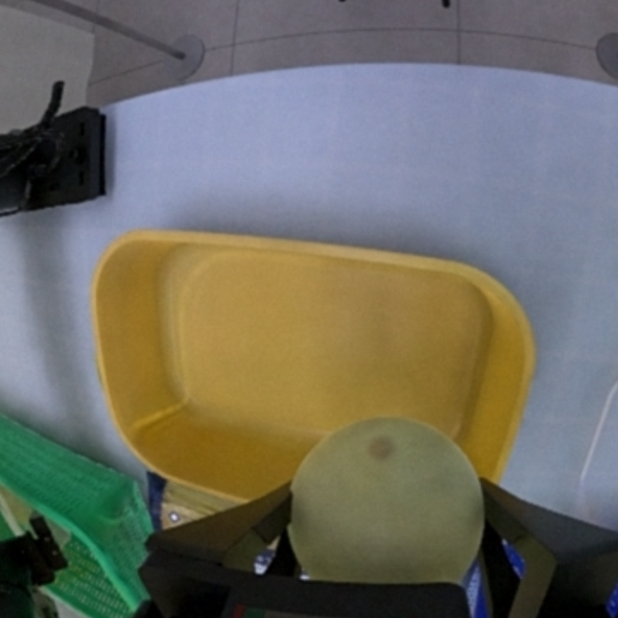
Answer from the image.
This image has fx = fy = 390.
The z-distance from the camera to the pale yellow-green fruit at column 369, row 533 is 0.094 m.
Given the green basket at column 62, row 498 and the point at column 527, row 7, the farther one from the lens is the point at column 527, row 7.
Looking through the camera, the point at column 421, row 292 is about 0.219 m away.
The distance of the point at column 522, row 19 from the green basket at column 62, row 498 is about 1.222 m.
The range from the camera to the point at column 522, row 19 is 0.671 m.
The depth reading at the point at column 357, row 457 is 0.112 m.
